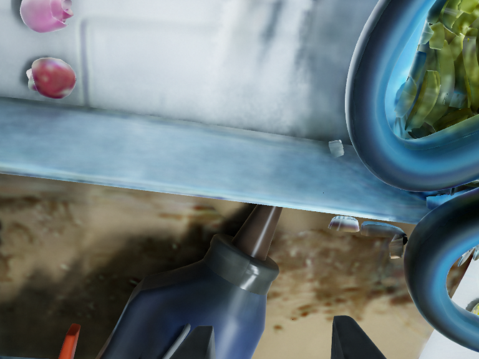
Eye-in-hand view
> fingertips to the small red ball at (62, 81), forward component along the gripper's pointing direction only?
5.2 cm along the approach axis.
> Tell me the horizontal and vertical moves to align the end effector with the small red ball at (62, 81).
4.7 cm left and 3.0 cm up to line up with the small red ball at (62, 81).
> Along the approach direction, how far must the gripper still advance to reach the surface at (229, 326)?
That'd be 2.8 cm.
> To point the jaws dead-on at the surface at (92, 158), how much should they move horizontally and vertically in the end effector's frame?
3.7 cm left and 2.1 cm up, roughly.
> Would you say the surface at (244, 273) is less than 6 cm from the gripper's fingertips? Answer yes or no.
Yes
